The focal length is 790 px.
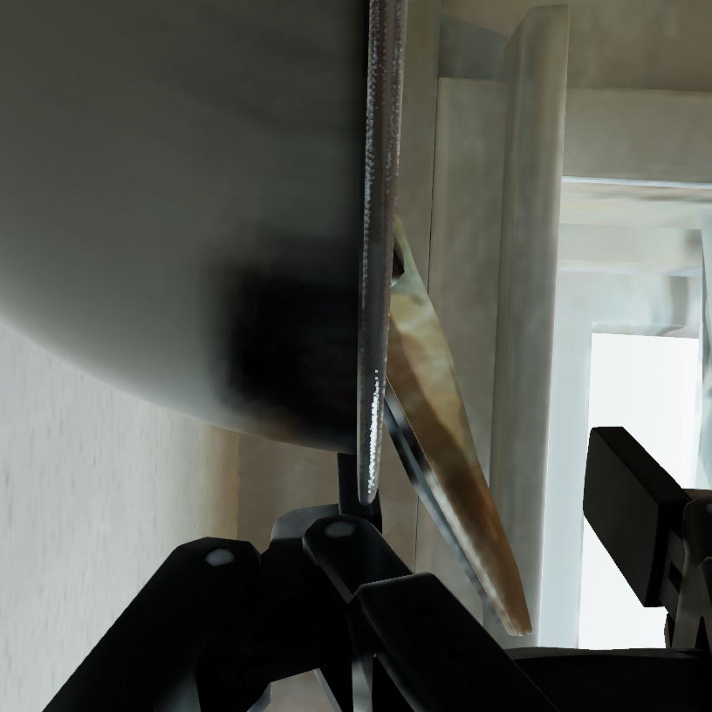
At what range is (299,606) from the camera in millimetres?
118

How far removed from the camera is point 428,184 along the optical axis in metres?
0.472

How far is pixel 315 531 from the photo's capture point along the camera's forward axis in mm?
123

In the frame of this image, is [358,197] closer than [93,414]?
Yes

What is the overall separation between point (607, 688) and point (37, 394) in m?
0.143

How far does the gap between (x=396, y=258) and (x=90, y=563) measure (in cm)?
13.4

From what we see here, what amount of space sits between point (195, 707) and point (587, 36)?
1.599 feet

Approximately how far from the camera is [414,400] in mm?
150

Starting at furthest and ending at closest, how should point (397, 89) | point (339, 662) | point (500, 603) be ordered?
point (500, 603) → point (339, 662) → point (397, 89)

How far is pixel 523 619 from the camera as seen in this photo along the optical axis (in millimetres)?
174

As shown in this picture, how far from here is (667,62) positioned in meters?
0.492

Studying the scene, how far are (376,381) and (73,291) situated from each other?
0.031m

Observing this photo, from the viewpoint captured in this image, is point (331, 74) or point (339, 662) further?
point (339, 662)

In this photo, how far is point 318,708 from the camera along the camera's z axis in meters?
0.453

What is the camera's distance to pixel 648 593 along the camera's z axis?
0.138 metres

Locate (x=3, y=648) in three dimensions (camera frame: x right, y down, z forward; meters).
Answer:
(-0.076, 0.063, 0.167)

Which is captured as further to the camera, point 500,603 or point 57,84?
point 500,603

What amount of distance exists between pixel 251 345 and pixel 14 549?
12.5 centimetres

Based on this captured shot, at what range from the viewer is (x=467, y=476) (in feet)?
0.534

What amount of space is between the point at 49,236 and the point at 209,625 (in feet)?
0.192

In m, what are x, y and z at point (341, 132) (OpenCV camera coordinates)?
(-0.001, -0.015, 0.056)

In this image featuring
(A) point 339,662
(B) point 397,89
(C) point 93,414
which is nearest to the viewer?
(B) point 397,89

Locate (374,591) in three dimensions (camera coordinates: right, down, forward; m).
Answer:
(0.002, 0.030, 0.099)
